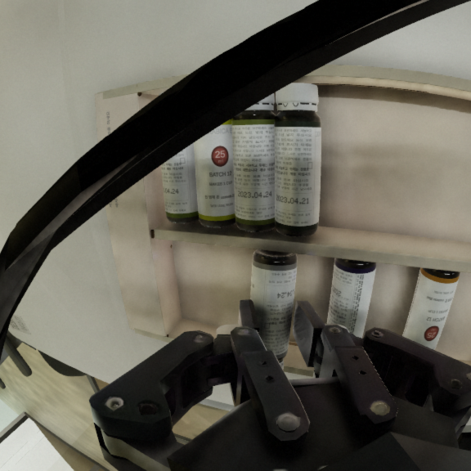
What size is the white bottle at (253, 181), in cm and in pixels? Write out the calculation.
Real size ~ 6.3 cm
Edge pixels: (253, 110), (253, 232)
Size in pixels = 232 - 110 = 122 px
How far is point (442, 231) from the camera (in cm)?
14.4
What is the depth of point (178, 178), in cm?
17.0
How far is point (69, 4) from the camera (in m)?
0.183
